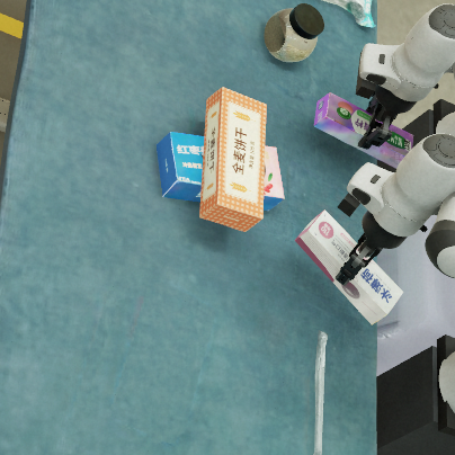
The longest side of the orange biscuit box seen at (247,119) is approximately 0.23 m.
Edge to edge, the orange biscuit box seen at (247,119) spans 0.10 m.
A string stretched from the blue box seen at (176,172) to the clear jar seen at (283,37) would measure 0.40 m.
From where the picture was taken, the clear jar seen at (283,37) is about 2.75 m away.
